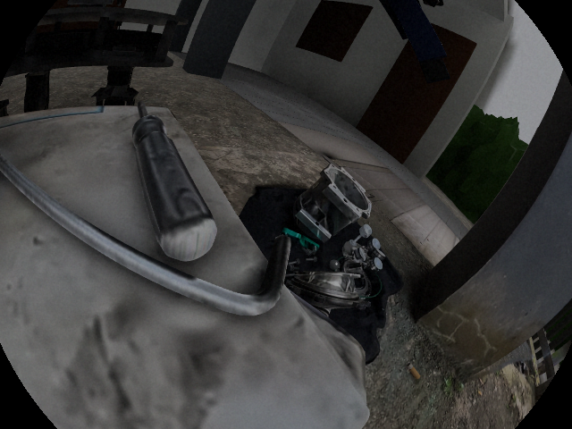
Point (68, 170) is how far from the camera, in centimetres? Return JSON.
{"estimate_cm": 7.8}

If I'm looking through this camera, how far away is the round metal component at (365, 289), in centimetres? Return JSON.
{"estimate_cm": 45.5}

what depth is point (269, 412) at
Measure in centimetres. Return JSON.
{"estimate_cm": 5.1}

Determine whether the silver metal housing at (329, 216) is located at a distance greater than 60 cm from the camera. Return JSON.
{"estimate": false}

